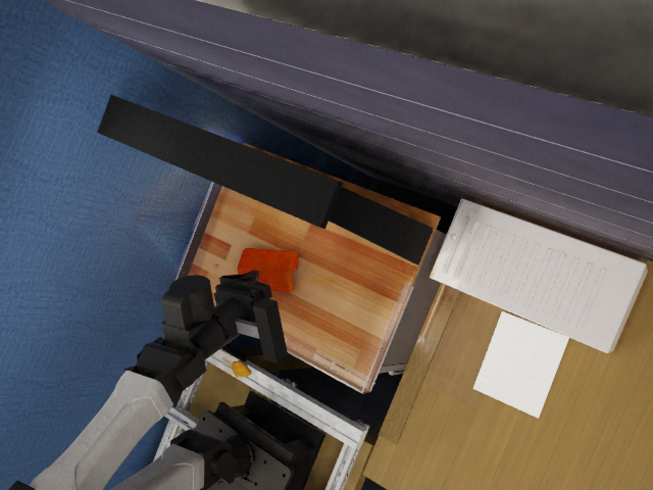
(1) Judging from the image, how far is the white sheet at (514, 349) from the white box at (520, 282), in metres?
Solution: Roughly 0.162 metres
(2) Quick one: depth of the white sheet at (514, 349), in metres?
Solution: Roughly 1.087 metres
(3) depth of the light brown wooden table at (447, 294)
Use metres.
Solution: Roughly 1.145 metres
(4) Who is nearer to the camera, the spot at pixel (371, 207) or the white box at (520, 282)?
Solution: The spot at pixel (371, 207)
